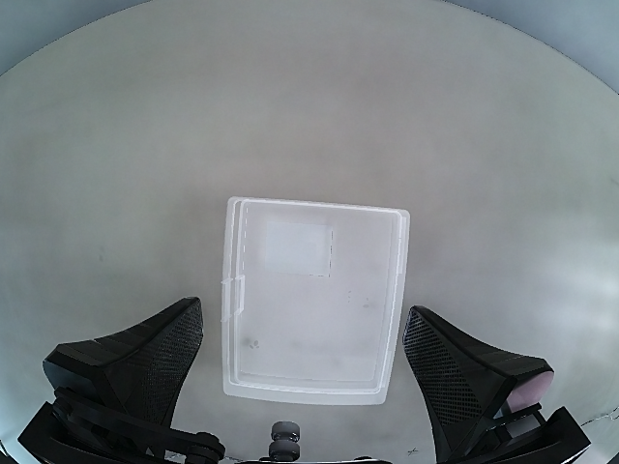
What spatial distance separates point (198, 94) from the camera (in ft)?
0.510

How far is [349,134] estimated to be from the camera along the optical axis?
0.510ft

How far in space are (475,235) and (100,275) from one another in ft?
0.860

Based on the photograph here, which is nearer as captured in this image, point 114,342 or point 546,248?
point 114,342

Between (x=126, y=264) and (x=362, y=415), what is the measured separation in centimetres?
19.1

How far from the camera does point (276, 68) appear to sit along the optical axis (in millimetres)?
156

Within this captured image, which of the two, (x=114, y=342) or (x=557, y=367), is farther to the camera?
(x=557, y=367)

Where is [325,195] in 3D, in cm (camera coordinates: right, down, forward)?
(0.9, -2.1, 15.5)

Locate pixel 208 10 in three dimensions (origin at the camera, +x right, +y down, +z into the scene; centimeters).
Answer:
(-8.1, -17.8, 15.6)

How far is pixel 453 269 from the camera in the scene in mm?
155

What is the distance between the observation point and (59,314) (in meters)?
0.154

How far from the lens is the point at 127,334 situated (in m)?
0.070

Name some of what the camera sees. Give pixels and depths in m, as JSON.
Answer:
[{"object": "clear case", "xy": [282, 293], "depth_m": 0.125}]

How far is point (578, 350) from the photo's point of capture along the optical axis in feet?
0.509

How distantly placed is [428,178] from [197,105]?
0.156m

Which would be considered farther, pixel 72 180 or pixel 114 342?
pixel 72 180

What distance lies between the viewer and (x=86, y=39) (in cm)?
15.6

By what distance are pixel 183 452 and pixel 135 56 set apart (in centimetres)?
24.9
